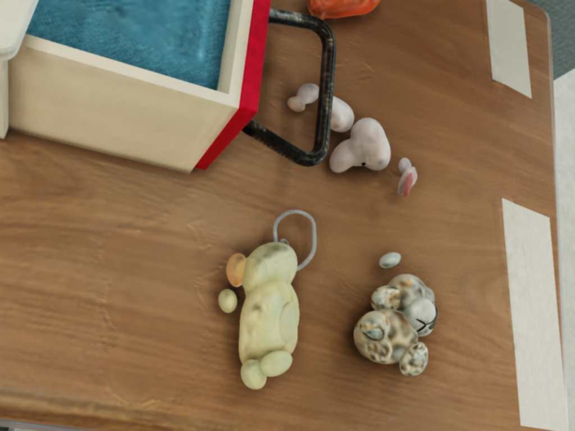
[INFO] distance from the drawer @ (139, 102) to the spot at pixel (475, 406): 11.3 inches.
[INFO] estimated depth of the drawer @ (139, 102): 11.0 inches.
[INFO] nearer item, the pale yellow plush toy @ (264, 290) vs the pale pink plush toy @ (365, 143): The pale yellow plush toy.
